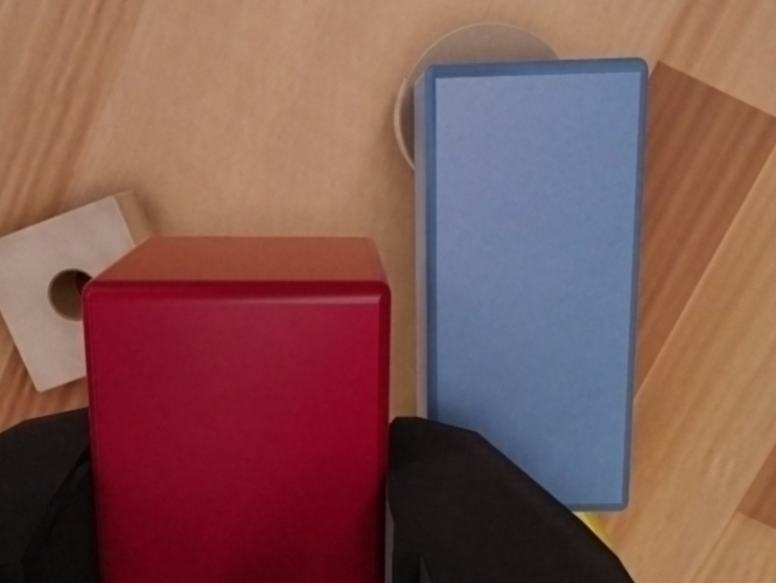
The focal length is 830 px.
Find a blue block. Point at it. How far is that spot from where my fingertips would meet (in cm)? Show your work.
Where the fingertips would meet: at (258, 496), depth ≈ 10.1 cm
Blue block: at (526, 362), depth ≈ 10.9 cm
Forward = object depth − fingertip depth = 10.9 − 10.1 = 0.8 cm
Right of the fingertips ≈ 3.4 cm
Down from the fingertips ≈ -1.6 cm
Total distance = √(forward² + right² + down²) = √(0.8² + 3.4² + (-1.6)²) = 3.8 cm
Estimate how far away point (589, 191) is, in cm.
10.4
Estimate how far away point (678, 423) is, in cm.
17.0
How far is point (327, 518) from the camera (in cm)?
8.2
